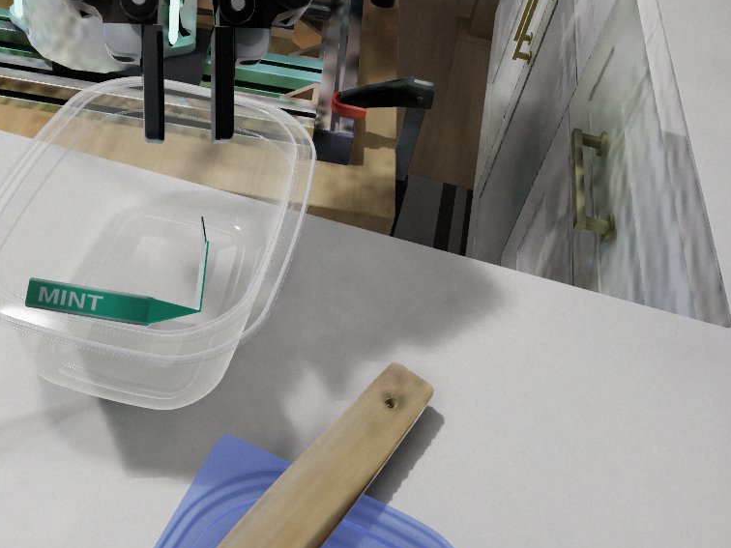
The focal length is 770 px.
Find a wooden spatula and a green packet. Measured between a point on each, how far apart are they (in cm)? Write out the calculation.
Wooden spatula: pixel (303, 507), depth: about 27.1 cm
Green packet: pixel (152, 308), depth: about 24.9 cm
Offset in the image plane: about 8.8 cm
Depth offset = 27.1 - 24.9 = 2.2 cm
Total distance = sqrt(offset in the image plane^2 + depth offset^2) = sqrt(8.8^2 + 2.2^2) = 9.1 cm
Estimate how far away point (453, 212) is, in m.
1.818
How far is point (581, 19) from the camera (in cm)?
102.9
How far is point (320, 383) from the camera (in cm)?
33.1
